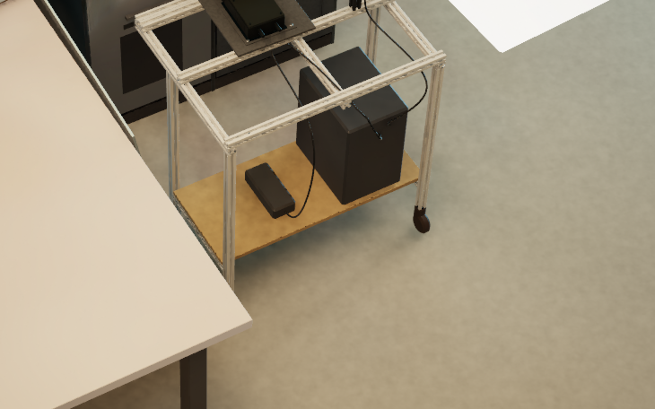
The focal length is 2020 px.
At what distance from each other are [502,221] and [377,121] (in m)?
0.546

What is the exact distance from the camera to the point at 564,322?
4687 millimetres

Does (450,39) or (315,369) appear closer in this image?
(315,369)

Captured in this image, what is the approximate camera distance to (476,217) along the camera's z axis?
15.987 feet

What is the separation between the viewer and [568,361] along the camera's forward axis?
15.151 feet

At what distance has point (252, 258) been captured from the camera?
187.50 inches

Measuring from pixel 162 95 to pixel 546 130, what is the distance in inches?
37.93

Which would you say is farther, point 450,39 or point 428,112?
point 450,39

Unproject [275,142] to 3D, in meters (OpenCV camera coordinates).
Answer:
(-0.130, -0.154, 4.995)

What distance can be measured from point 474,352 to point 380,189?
0.434 meters

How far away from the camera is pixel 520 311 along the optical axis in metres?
4.700

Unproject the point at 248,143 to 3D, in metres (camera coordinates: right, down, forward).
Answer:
(-0.196, -0.150, 4.987)

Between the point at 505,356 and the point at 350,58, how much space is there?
767 mm

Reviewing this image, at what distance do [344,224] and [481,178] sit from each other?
37.2cm

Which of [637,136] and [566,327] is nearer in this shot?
[566,327]

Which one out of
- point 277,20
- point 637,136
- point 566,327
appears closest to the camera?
point 277,20

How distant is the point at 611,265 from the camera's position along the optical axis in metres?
4.800

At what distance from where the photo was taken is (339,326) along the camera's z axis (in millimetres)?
4649

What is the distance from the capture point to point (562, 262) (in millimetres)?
4798

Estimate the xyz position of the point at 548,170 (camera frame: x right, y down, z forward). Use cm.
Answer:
(54.5, -8.3, 497.7)

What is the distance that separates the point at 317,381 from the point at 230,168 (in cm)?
58.9

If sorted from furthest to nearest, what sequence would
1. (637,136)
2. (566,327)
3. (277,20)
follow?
(637,136), (566,327), (277,20)

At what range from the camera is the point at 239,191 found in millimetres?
4668
